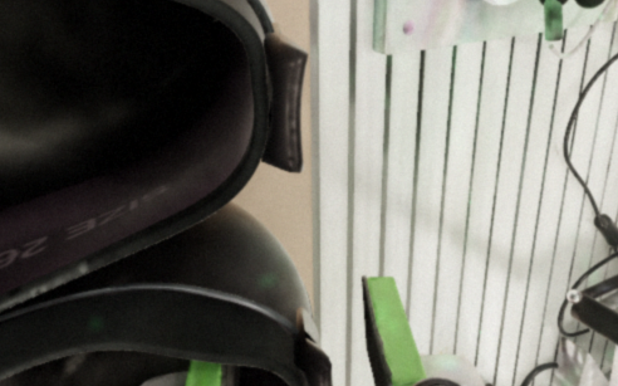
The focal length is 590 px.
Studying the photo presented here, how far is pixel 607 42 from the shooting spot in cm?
51.2

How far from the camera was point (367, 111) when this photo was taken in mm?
409

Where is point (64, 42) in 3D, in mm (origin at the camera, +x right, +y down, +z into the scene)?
(-58, -36, 139)

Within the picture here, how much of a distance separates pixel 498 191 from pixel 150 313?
437mm

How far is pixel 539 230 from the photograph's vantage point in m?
0.559

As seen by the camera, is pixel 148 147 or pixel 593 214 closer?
pixel 148 147

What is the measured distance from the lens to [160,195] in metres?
0.119

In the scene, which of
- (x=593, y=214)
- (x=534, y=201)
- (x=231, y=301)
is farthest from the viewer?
(x=593, y=214)

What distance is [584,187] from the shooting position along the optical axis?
1.846 ft

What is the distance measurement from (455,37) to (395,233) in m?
0.154

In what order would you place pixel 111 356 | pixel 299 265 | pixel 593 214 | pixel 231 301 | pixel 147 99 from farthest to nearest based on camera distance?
pixel 593 214 → pixel 299 265 → pixel 111 356 → pixel 147 99 → pixel 231 301

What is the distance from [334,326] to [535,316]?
0.251 metres

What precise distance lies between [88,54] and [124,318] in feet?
0.219

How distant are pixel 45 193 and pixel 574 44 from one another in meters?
0.467

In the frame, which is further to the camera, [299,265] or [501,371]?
[501,371]

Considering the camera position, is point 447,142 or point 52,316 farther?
point 447,142

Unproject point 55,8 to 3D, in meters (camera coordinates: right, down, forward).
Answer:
(-0.059, -0.043, 0.135)

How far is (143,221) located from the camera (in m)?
0.107

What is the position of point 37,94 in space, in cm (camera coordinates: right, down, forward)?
(-6.5, -2.4, 14.0)

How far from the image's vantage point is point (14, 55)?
13.5cm

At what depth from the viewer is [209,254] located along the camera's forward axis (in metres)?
0.136

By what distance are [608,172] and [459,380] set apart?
0.531 m

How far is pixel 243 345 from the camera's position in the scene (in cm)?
11.9
